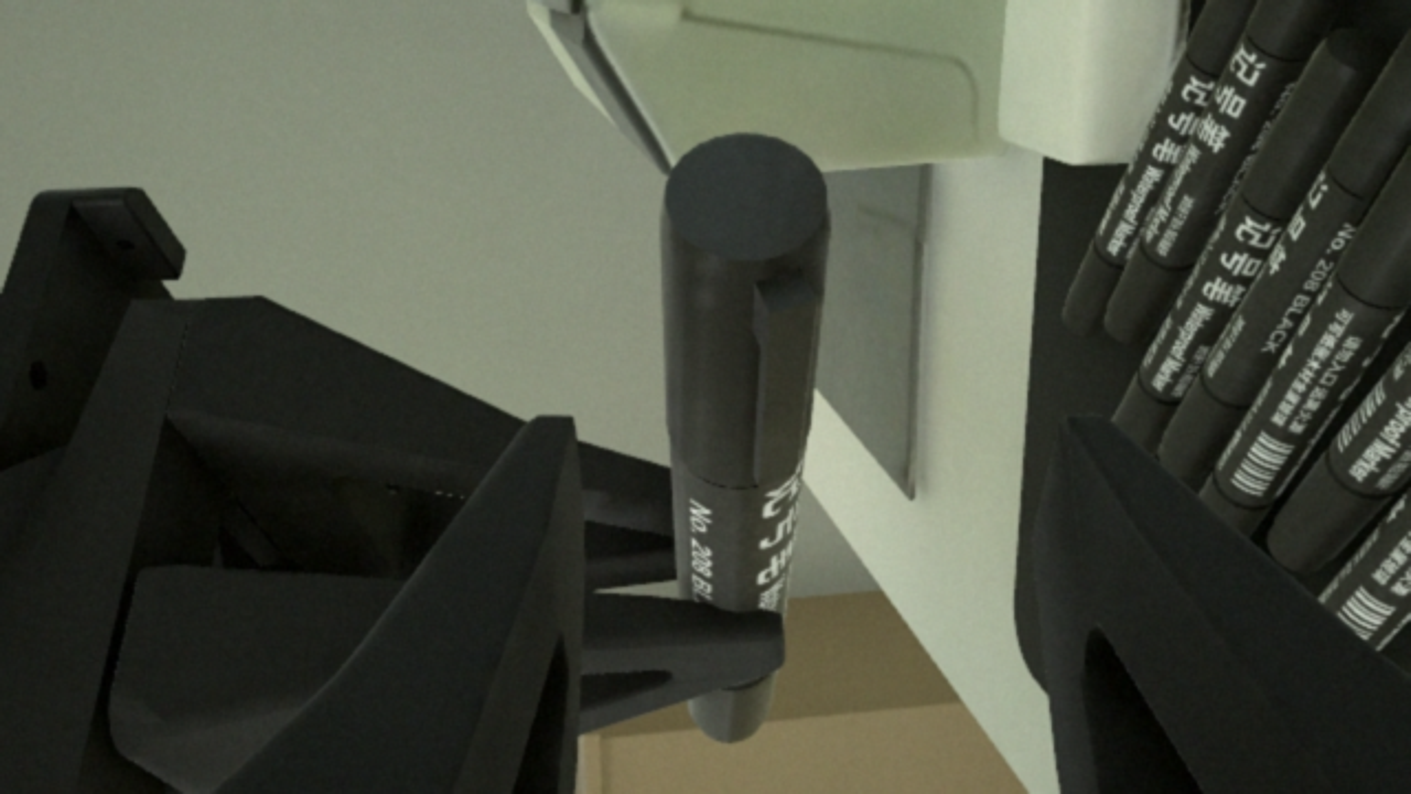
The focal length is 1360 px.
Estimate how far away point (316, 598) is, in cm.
15.8
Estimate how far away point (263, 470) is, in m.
0.177
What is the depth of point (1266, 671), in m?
0.064
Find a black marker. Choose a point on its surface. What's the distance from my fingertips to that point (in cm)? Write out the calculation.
Where the fingertips would meet: at (813, 473), depth ~ 10.0 cm
Black marker: at (730, 230), depth ~ 11.0 cm
Ahead = object depth - fingertip depth = 11.0 - 10.0 = 1.0 cm
Right of the fingertips ~ -0.6 cm
Down from the fingertips ~ -1.9 cm
Straight-line distance = sqrt(ahead**2 + right**2 + down**2) = sqrt(1.0**2 + (-0.6)**2 + (-1.9)**2) = 2.2 cm
